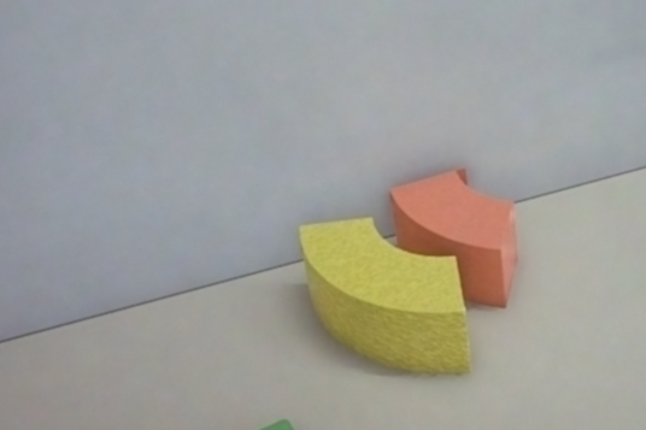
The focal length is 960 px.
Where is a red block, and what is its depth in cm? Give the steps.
Pixel: (424, 213)
Edge pixels: (405, 185), (514, 271)
Size in the image = sqrt((514 - 405)^2 + (271 - 185)^2) = 139 px
Physical size: about 9.3 cm
Distance = focal length * physical size / size in the image = 960 * 9.3 / 139 = 64.2 cm
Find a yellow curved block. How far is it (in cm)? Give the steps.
Pixel: (356, 300)
Edge pixels: (377, 232), (392, 367)
Size in the image = sqrt((392 - 377)^2 + (367 - 232)^2) = 136 px
Physical size: about 8.4 cm
Distance = focal length * physical size / size in the image = 960 * 8.4 / 136 = 59.3 cm
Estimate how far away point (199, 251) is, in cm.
65.3
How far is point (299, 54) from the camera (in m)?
0.609
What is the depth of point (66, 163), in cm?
59.7
